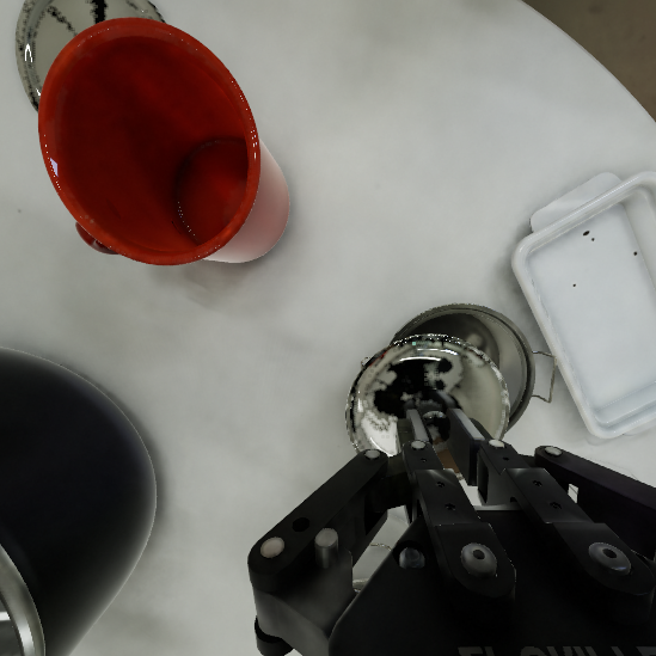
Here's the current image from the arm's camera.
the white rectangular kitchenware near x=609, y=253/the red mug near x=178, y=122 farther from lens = white rectangular kitchenware
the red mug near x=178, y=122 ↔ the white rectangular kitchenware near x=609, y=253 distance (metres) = 0.29
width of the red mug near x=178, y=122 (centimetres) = 9
